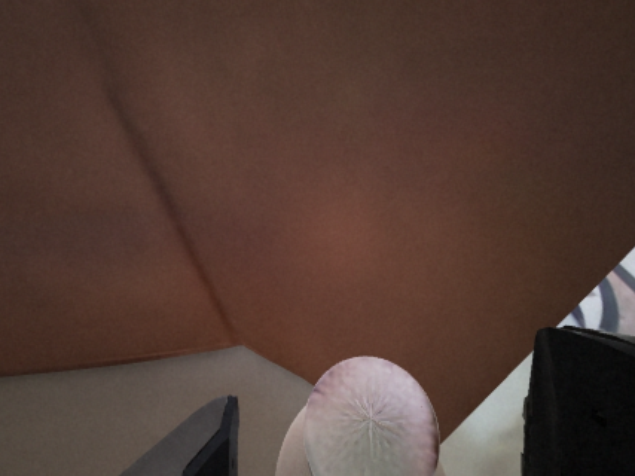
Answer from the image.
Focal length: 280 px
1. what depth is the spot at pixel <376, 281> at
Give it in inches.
Around 4.9 in
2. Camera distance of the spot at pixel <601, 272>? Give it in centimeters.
Around 6.9 cm
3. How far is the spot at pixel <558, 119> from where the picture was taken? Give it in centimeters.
Around 5.6 cm
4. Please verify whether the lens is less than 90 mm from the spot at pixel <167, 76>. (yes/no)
No
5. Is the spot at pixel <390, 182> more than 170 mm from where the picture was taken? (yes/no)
No
